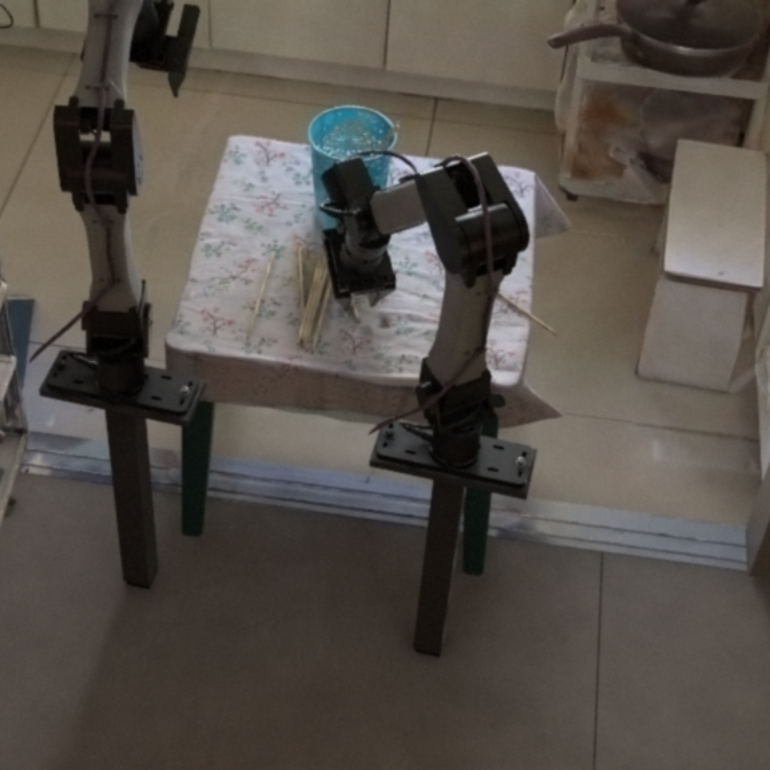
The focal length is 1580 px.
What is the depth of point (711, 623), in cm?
245.3
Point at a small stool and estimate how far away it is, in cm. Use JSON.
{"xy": [719, 197], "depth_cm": 275.4}
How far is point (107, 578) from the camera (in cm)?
245.8
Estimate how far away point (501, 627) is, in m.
2.43
